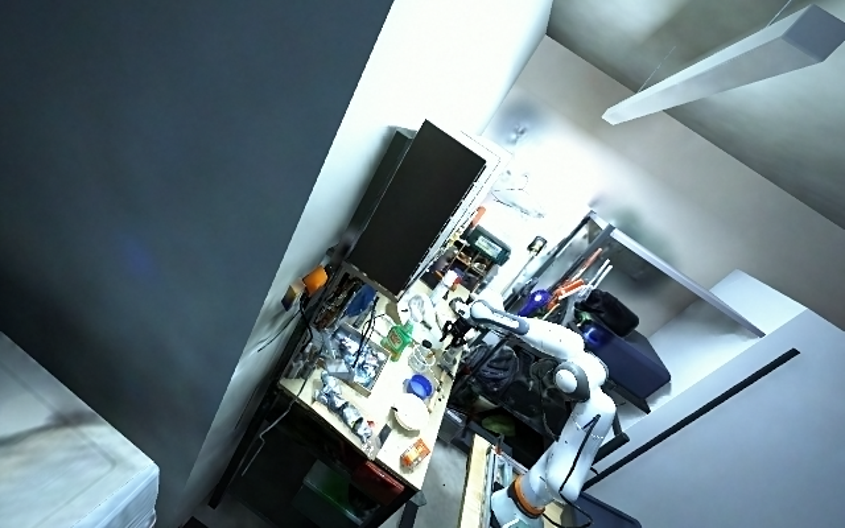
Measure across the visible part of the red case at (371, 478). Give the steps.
Physical size ~ 16.5 cm
Edges: (356, 467), (395, 497)
Size in pixels = sqrt((395 - 356)**2 + (497 - 467)**2) = 49 px
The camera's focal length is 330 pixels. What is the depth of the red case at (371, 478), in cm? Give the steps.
Distance = focal length * physical size / size in pixels = 330 * 16.5 / 49 = 111.1 cm
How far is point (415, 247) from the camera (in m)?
0.794
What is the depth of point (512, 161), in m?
2.162
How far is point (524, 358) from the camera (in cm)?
228.1
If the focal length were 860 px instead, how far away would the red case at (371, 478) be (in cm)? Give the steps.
Distance = focal length * physical size / size in pixels = 860 * 16.5 / 49 = 289.6 cm
